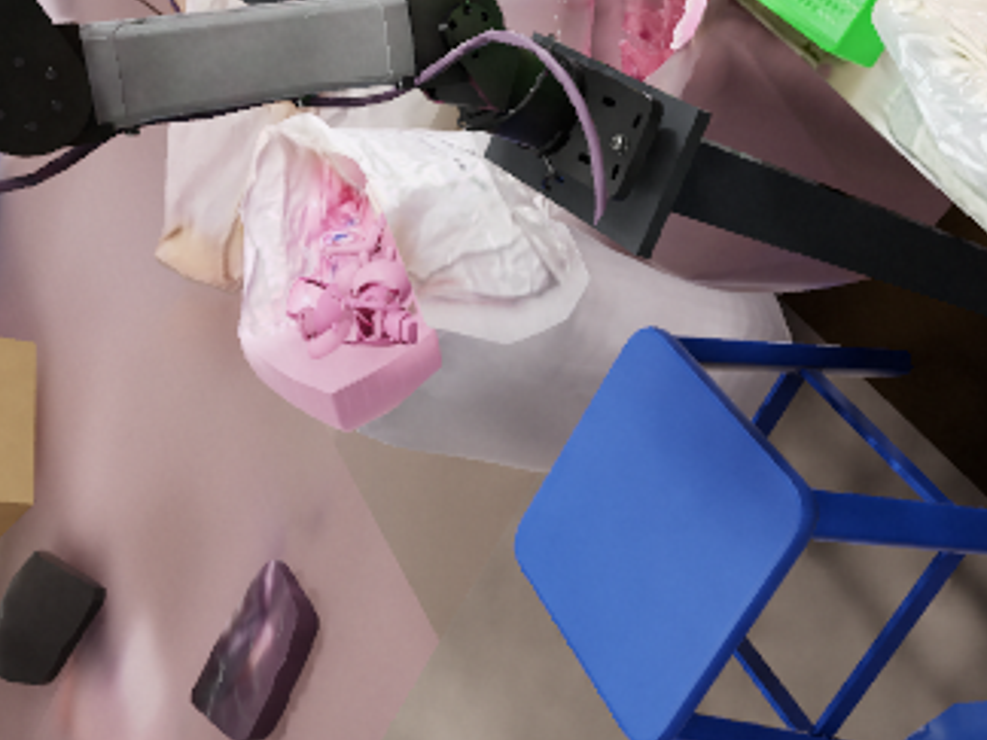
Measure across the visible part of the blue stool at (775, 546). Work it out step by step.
True size ≈ 36.2 cm
Edges: (618, 722), (879, 432)
Apparent size = √((879 − 618)² + (722 − 432)²) = 390 px
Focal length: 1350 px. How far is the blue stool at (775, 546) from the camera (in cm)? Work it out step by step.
Distance from the camera = focal length × true size ÷ apparent size = 1350 × 36.2 ÷ 390 = 125.3 cm
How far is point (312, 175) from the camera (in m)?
1.413
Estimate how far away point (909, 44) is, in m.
0.730
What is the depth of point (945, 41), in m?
0.721
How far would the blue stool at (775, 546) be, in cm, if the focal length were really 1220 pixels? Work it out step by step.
Distance from the camera = focal length × true size ÷ apparent size = 1220 × 36.2 ÷ 390 = 113.2 cm
